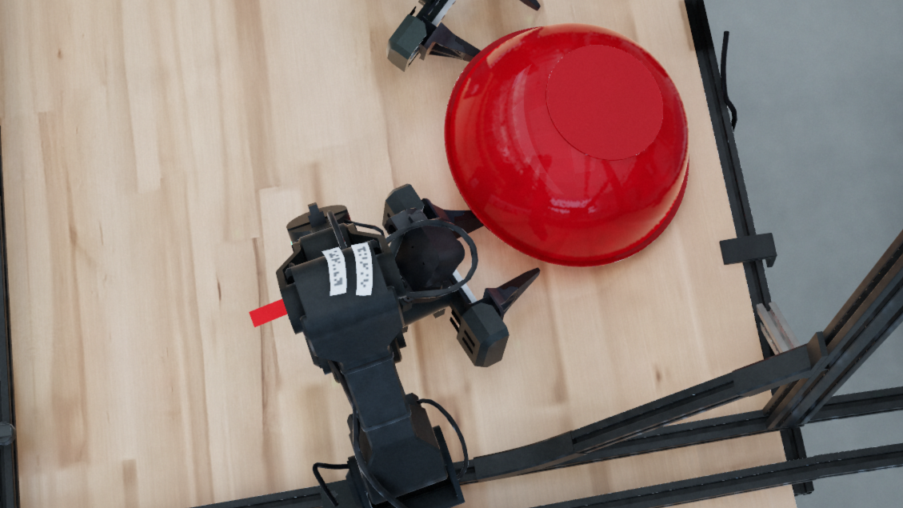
Operator: Tell me if the red bowl is wider than 0.34 feet.
Robot: Yes
